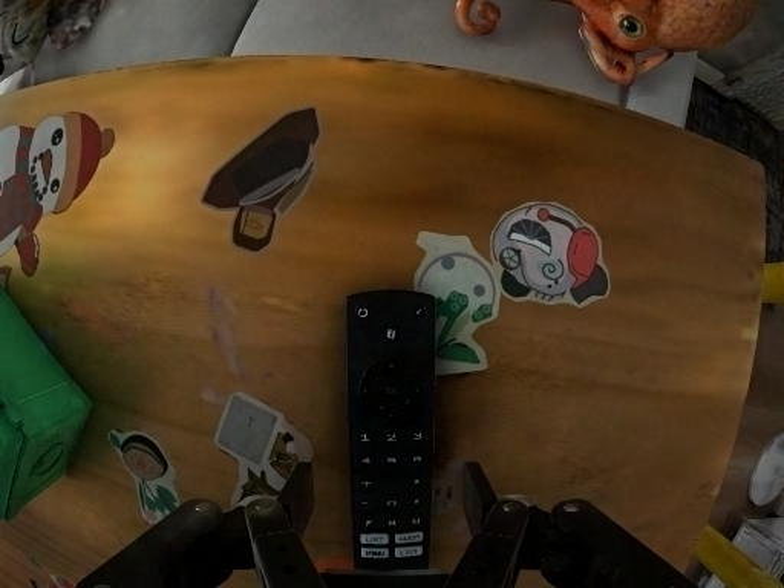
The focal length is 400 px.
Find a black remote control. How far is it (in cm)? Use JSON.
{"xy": [380, 454], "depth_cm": 16.4}
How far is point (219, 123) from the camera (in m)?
0.17
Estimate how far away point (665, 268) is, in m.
0.18
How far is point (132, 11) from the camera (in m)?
0.67
